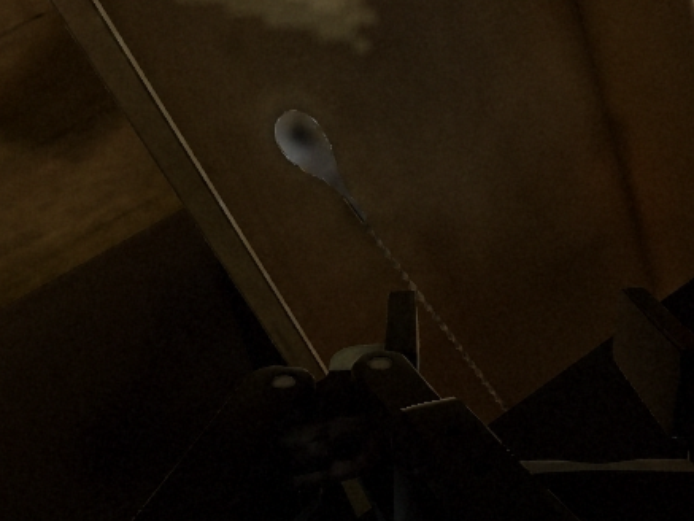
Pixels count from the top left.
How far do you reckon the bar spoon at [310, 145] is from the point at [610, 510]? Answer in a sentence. Taking depth into account, the bar spoon at [310, 145] and the point at [610, 510] are 26.5 centimetres apart.
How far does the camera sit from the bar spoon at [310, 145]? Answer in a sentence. The distance between the lens and the bar spoon at [310, 145] is 32.4 centimetres.
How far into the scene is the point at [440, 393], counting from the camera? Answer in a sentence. Relative to the camera, the point at [440, 393] sits at a depth of 41.3 centimetres.
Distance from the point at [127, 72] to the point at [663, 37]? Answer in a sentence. Between the point at [663, 37] and the point at [127, 72], the distance is 26.7 centimetres.
